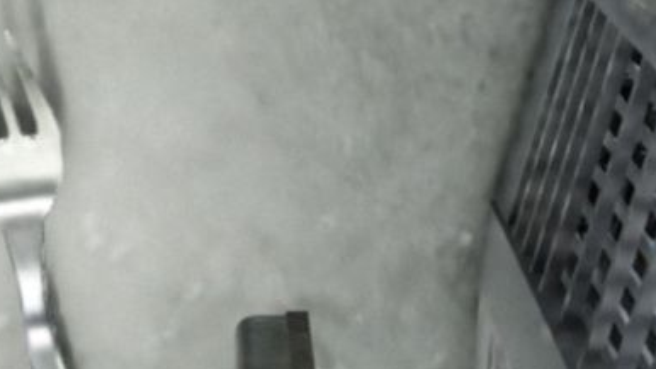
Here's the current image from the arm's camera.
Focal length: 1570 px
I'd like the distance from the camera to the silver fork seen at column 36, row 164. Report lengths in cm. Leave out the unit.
32.8

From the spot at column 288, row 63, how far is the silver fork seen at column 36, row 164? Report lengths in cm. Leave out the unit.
5.7

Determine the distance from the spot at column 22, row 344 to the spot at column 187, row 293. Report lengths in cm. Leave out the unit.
3.9

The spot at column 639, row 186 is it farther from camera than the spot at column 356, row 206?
No

